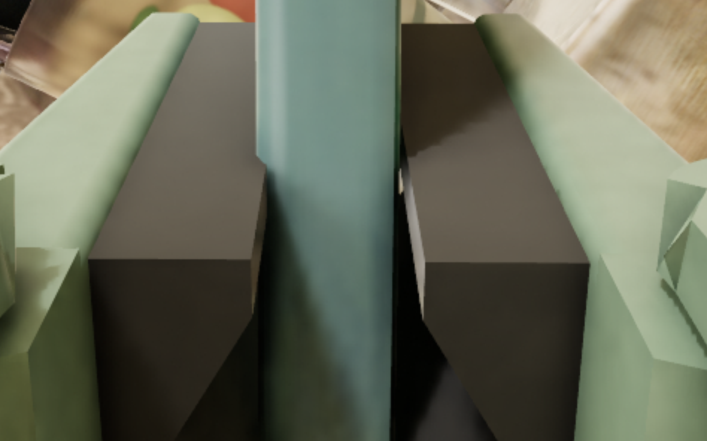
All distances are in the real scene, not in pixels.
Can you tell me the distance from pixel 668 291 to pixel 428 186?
0.058 ft

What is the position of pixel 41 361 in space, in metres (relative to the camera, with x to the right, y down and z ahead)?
(-0.012, 0.005, 0.046)

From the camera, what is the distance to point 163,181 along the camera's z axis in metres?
0.06

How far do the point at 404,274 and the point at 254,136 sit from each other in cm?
2.4

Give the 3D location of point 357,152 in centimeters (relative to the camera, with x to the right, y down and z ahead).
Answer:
(0.0, -0.4, 6.7)

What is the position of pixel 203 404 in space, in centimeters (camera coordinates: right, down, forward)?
(-0.8, 1.0, 6.7)

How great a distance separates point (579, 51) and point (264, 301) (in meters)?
0.35

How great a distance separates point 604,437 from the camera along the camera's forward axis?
52mm

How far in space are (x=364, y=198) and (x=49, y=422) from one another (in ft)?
0.08

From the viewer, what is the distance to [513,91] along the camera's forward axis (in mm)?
80

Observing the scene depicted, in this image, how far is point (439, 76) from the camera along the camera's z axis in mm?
85

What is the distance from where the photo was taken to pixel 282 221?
2.65 inches

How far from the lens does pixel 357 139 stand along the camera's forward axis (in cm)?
6.6

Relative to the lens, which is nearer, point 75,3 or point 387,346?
point 387,346

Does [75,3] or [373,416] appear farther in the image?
[75,3]

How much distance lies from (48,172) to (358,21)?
0.061ft

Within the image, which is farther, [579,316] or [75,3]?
[75,3]

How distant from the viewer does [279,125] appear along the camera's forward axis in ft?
0.22

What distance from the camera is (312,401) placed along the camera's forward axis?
2.74 inches

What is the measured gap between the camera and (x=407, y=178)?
0.07 m
